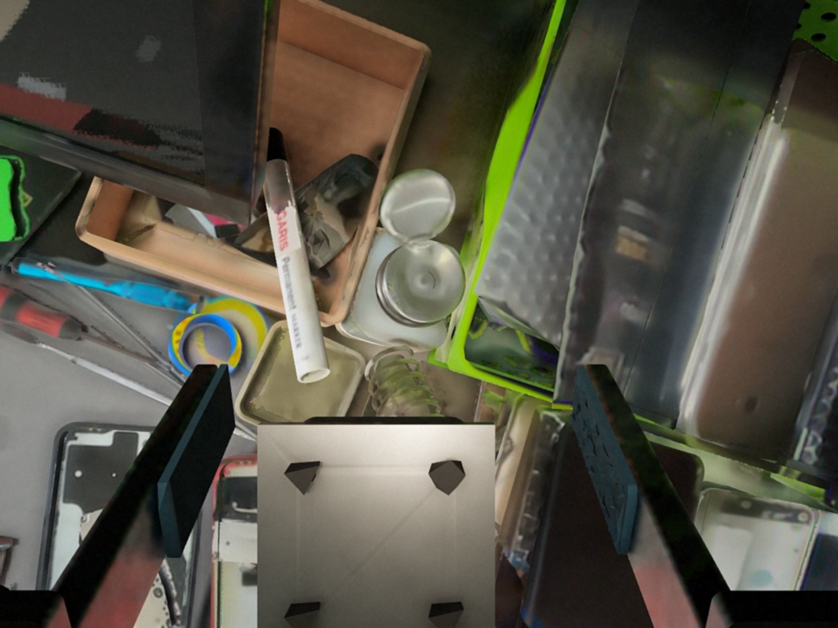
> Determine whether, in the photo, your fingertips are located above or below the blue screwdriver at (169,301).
Below.
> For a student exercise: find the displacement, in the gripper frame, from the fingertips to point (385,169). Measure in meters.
0.011 left, 0.022 up, 0.179 forward
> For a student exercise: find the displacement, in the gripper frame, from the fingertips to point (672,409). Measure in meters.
0.133 right, 0.091 down, 0.140 forward
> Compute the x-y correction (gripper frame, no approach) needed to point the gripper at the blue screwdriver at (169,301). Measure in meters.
0.122 left, 0.042 down
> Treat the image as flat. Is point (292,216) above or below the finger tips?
Above.
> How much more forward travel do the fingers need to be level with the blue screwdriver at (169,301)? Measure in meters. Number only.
0.165
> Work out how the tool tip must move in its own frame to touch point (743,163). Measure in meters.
0.170 right, 0.022 up, 0.194 forward
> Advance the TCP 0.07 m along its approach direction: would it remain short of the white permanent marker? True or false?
True.
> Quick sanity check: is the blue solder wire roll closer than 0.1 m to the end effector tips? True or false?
False.
